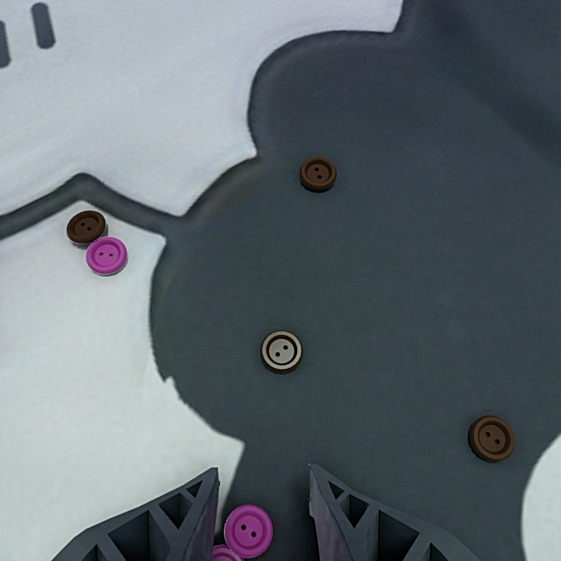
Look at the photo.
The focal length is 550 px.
Q: How far away does the brown button at <82, 233> sit from the point where this was shot? Report lengths in meters.
A: 0.156
Q: What's the range from the camera to pixel <425, 554>? Report lengths in meters.
A: 0.075
Q: i need the depth for the pink button at <240, 542>
Report lengths in meters.
A: 0.128
Q: I'd like to know which is nearer the camera: pixel <194, 510> or pixel <78, 216>.
A: pixel <194, 510>
Q: Let me know the depth of pixel <470, 429>. Report lengths in meters.
A: 0.141
Q: How far does the camera sit from pixel <368, 557>? Report lengths in meters.
A: 0.082
Q: Based on this photo, what's the distance between the brown button at <82, 233> and pixel <78, 216>? Report lengths in meters.
A: 0.006
Q: Need depth of pixel <374, 548> from the camera. Report lengths in meters.
A: 0.087
